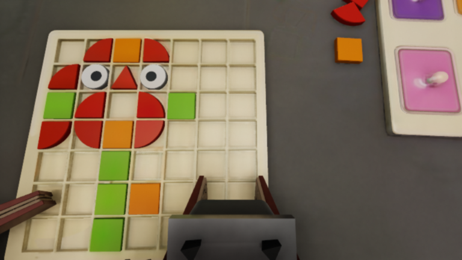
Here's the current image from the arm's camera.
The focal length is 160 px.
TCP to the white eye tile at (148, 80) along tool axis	2.1 inches
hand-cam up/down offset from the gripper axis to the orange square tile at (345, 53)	4.3 inches up
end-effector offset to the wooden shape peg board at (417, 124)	7.1 inches right / 1.7 inches up / 1.6 inches forward
